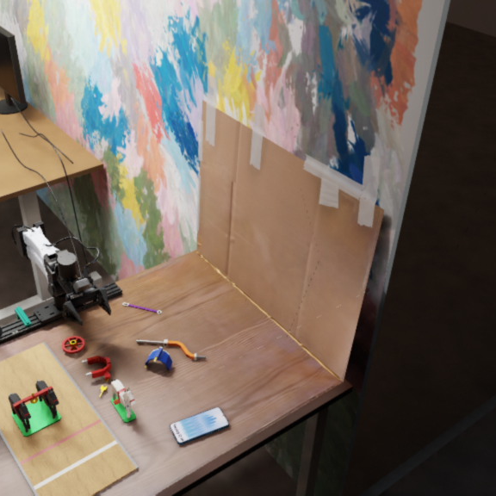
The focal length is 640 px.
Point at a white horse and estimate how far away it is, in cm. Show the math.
Pixel: (123, 403)
Opposite edges: (113, 379), (131, 420)
Size in the image = √((131 - 113)² + (420 - 379)²) = 45 px
Physical size ≈ 12.9 cm
Depth = focal length × physical size / size in the image = 640 × 12.9 / 45 = 183.5 cm
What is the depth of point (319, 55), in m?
1.623
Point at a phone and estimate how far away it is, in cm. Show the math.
Pixel: (191, 431)
Opposite edges: (173, 435), (224, 415)
Size in the image = √((224 - 173)² + (435 - 415)²) = 55 px
Physical size ≈ 15.8 cm
Depth = focal length × physical size / size in the image = 640 × 15.8 / 55 = 183.9 cm
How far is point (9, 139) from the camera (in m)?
3.249
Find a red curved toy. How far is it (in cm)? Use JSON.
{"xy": [107, 362], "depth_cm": 196.4}
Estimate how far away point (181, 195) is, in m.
2.520
